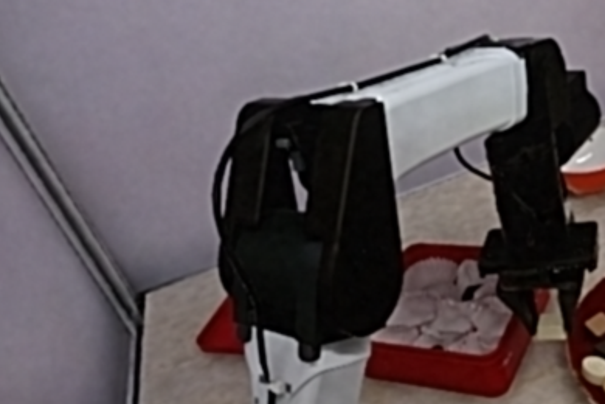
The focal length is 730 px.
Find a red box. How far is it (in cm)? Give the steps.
Position in the image: (458, 378)
Opposite edges: (380, 379), (525, 351)
Size in the image = √((525 - 380)² + (379 - 351)²) = 148 px
True size ≈ 16.7 cm
Distance from the camera = focal length × true size / size in the image = 730 × 16.7 / 148 = 82.4 cm
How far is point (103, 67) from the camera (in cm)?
99.4
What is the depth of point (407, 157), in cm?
43.5
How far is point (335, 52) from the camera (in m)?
1.057
